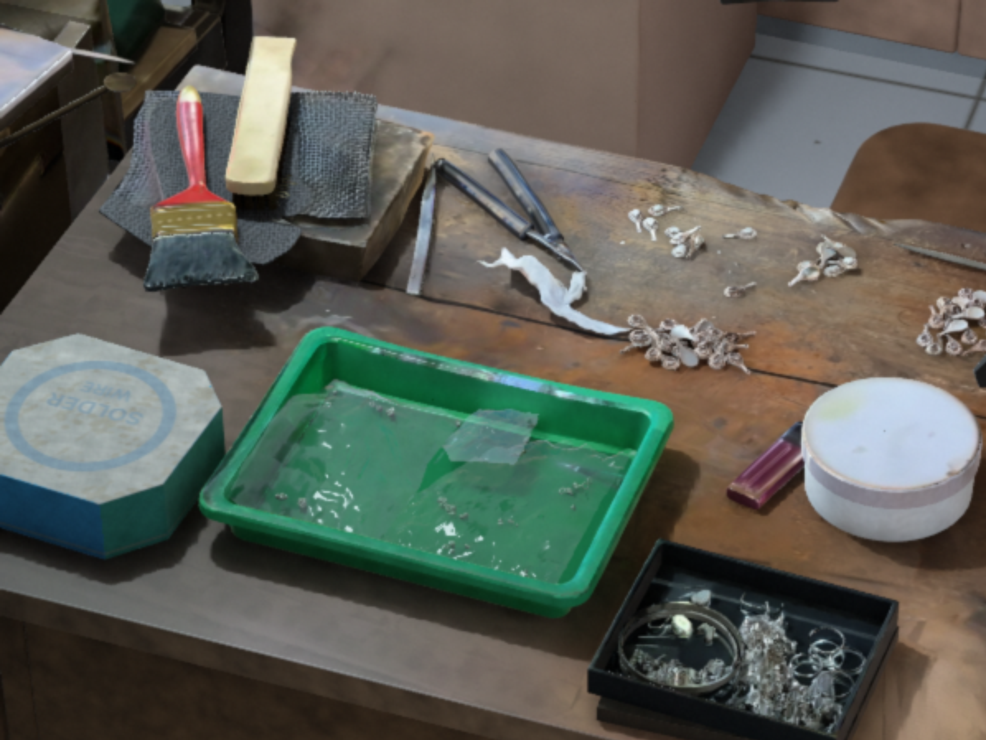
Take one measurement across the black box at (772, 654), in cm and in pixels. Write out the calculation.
Actual span ≈ 14.9 cm
Edges: (618, 611), (870, 682)
Span in the image = sqrt((870 - 618)^2 + (682 - 611)^2) = 262 px
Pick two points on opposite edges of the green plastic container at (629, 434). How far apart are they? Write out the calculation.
Actual span ≈ 23.8 cm
Edges: (249, 421), (631, 516)
Span in the image = sqrt((631 - 249)^2 + (516 - 421)^2) = 394 px
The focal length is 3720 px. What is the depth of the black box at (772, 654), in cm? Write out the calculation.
Distance = focal length * actual span / span in the image = 3720 * 14.9 / 262 = 211.6 cm
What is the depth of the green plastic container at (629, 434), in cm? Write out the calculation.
Distance = focal length * actual span / span in the image = 3720 * 23.8 / 394 = 224.7 cm
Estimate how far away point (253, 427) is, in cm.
219.1
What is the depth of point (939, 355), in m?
2.302
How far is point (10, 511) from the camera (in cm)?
215.6
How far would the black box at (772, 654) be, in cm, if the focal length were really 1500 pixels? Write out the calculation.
Distance = focal length * actual span / span in the image = 1500 * 14.9 / 262 = 85.3 cm
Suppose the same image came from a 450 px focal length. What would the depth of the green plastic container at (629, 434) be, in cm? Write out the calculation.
Distance = focal length * actual span / span in the image = 450 * 23.8 / 394 = 27.2 cm
